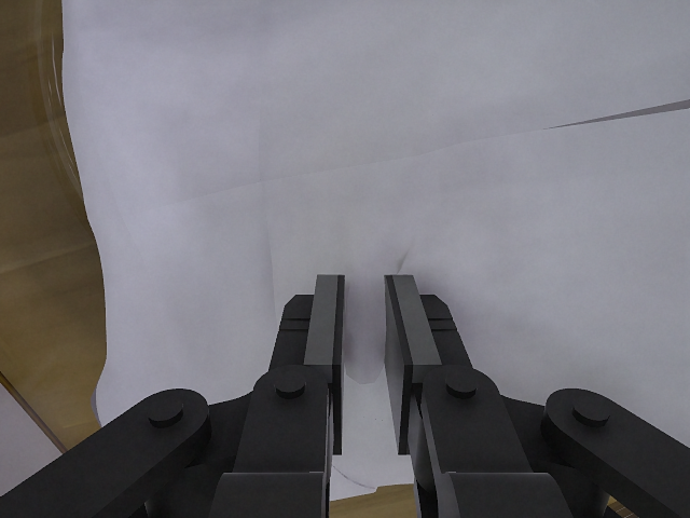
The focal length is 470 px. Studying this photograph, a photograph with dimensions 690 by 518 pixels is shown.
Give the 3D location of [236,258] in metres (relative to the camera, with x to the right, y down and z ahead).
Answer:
(-0.039, 0.000, 0.169)

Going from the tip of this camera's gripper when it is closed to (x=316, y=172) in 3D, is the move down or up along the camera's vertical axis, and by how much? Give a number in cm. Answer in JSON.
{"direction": "up", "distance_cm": 4.2}

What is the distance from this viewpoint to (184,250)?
0.182 meters

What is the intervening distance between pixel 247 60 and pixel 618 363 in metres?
0.156

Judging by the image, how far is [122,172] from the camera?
182mm

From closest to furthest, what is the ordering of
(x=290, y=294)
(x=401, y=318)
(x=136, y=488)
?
1. (x=136, y=488)
2. (x=401, y=318)
3. (x=290, y=294)

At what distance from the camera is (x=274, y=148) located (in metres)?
0.158

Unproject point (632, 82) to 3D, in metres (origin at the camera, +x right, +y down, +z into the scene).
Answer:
(0.057, -0.035, 0.094)

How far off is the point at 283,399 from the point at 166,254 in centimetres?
13.1

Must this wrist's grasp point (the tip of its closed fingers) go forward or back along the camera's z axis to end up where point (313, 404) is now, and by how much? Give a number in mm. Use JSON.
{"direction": "back", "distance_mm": 42}

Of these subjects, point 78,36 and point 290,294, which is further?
point 78,36

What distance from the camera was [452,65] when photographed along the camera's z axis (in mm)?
118

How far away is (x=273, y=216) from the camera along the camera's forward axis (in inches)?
6.20

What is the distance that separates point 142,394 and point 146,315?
1.45 inches

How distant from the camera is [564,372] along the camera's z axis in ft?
0.362

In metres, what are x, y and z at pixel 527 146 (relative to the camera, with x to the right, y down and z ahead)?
(0.041, -0.025, 0.106)

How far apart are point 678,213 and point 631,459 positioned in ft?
0.177

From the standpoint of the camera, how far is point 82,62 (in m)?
0.178

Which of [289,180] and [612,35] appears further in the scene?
[289,180]

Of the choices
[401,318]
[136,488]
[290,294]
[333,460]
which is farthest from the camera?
[333,460]

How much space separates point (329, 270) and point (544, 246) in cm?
5.5

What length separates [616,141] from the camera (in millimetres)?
97

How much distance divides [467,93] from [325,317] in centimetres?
6.4

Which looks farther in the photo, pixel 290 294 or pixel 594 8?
pixel 290 294

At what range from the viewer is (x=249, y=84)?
0.566 ft

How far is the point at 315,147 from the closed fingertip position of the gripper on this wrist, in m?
0.060

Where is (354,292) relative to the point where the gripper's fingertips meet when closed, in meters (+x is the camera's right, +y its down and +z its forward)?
(-0.003, -0.007, 0.002)
